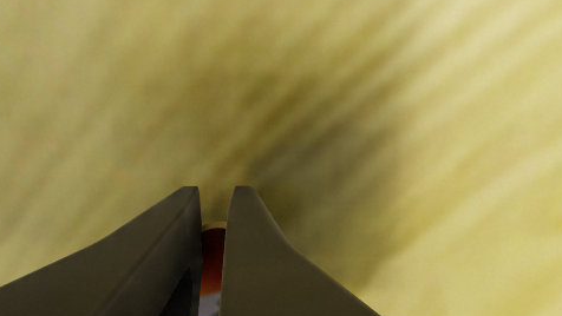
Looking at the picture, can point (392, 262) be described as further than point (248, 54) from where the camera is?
Yes

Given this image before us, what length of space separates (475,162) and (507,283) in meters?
0.033

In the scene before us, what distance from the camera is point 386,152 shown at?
0.119m

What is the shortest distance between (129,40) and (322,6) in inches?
1.33

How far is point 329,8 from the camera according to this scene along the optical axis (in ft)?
0.343

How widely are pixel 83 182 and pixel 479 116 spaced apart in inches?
3.03

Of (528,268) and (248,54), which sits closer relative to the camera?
(248,54)

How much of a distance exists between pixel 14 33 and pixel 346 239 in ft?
0.244

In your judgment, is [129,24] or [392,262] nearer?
[129,24]

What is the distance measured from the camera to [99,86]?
0.111 meters

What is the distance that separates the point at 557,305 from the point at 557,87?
0.055m

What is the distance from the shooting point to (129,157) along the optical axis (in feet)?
0.391

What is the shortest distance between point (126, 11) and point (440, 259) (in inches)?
3.18

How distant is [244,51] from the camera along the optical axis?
0.355 feet

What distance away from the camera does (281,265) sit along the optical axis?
0.209 feet

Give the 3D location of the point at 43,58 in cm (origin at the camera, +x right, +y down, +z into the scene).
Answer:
(-4.2, -1.8, 10.9)

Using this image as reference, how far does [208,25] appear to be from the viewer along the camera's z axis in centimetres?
10.6

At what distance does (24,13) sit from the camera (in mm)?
105

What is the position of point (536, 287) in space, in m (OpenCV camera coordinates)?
(0.056, 0.028, 0.136)

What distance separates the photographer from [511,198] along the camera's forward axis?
0.124 m

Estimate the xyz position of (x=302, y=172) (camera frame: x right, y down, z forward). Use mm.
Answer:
(4, 3, 121)
